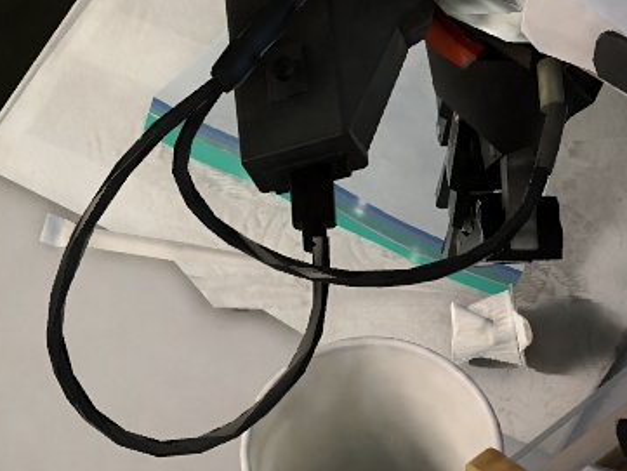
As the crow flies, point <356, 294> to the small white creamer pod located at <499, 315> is 6.6 centimeters.
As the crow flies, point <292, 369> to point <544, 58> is 13.3 centimeters.
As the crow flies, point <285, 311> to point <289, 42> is 25.8 centimeters.
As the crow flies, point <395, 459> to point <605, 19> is 24.1 centimeters.
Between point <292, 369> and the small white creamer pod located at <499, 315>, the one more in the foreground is point <292, 369>.
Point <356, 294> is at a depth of 96.3 centimeters.
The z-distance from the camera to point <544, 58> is 74.4 centimeters.
